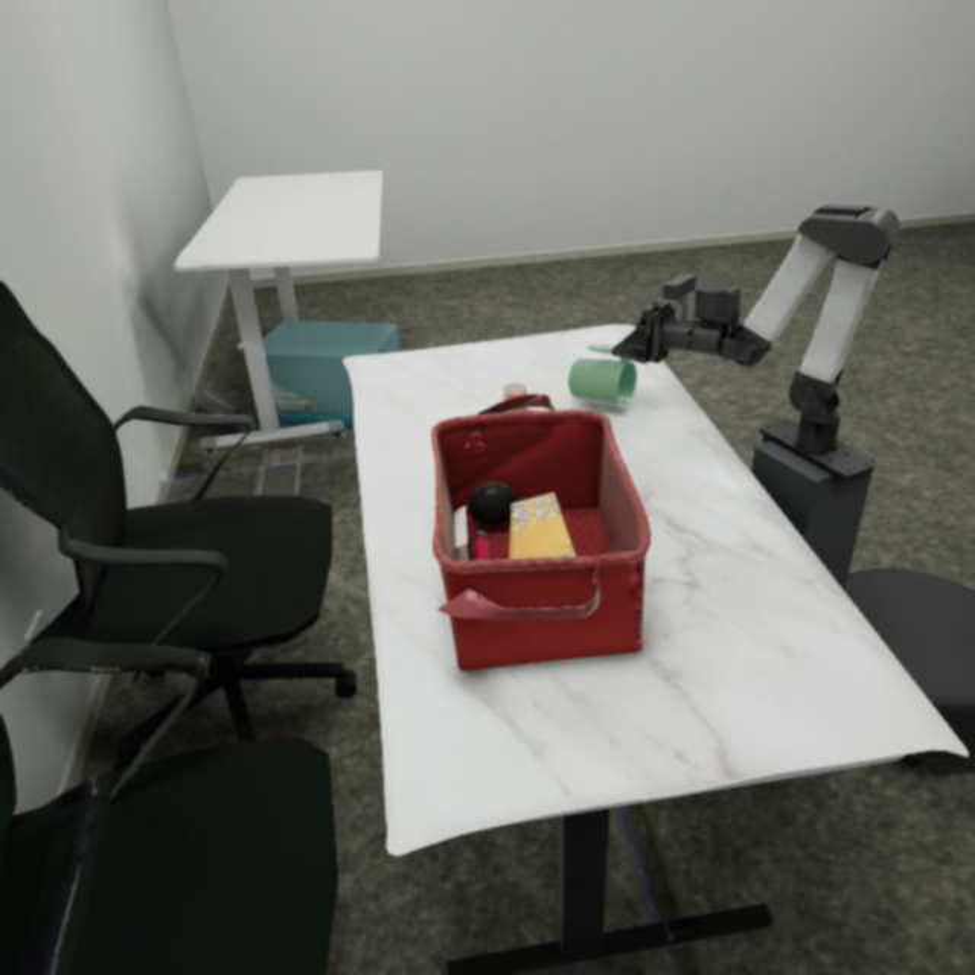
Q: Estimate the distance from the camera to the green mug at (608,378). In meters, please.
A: 1.56
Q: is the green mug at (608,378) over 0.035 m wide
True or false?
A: true
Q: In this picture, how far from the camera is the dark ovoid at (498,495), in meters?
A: 1.26
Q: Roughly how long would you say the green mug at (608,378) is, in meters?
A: 0.13
